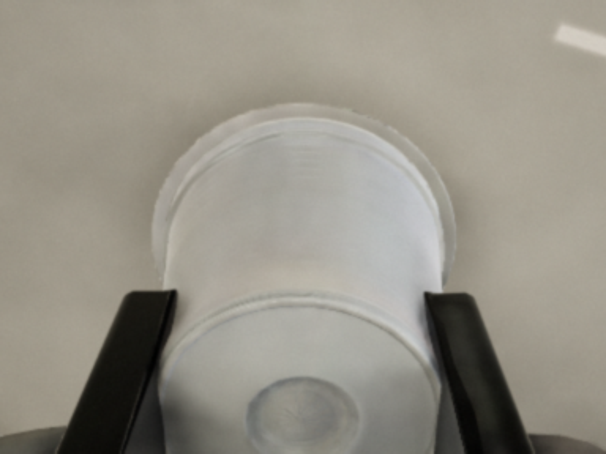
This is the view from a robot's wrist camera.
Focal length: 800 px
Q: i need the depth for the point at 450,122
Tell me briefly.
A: Roughly 15.6 cm from the viewpoint.
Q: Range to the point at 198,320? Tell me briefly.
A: Depth: 9.5 cm.
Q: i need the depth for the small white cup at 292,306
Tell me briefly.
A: Close to 9.2 cm.
